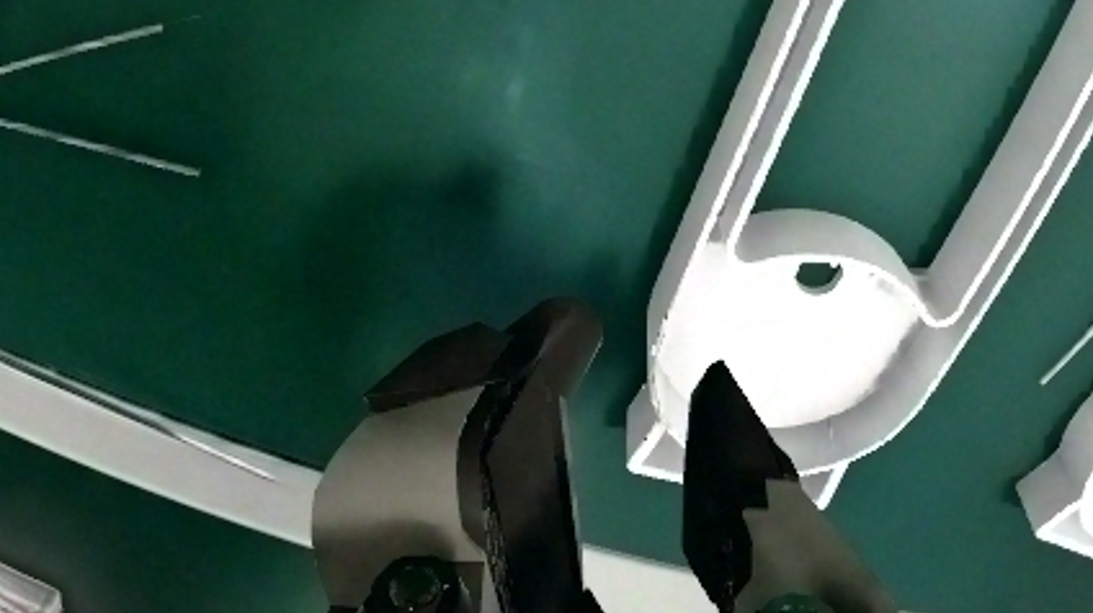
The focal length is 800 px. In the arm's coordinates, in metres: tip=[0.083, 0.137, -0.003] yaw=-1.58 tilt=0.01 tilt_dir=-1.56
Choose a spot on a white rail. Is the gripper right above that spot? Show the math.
White rail: pixel (179, 446)
Spot straight below the gripper: (640, 253)
Gap right in the picture ≈ -0.131 m
Gap up in the picture ≈ -0.056 m
Picture right, in the arm's axes = (cos(yaw), sin(yaw)) = (cos(-1.58), sin(-1.58)) = (-0.009, -1.000)
Picture up, in the arm's axes = (-sin(yaw), cos(yaw)) = (1.000, -0.009)
Move = gap right × picture right + gap up × picture up = -0.131 × (-0.009, -1.000) + (-0.056) × (1.000, -0.009) = (-0.055, 0.132) m
New position = tip + move = (0.083, 0.137) + (-0.055, 0.132) = (0.028, 0.269) m
Distance to move = √((-0.055)² + 0.132²) = 0.143 m
Lined up (within 0.02 m)? 0.143 ≥ 0.02, so no
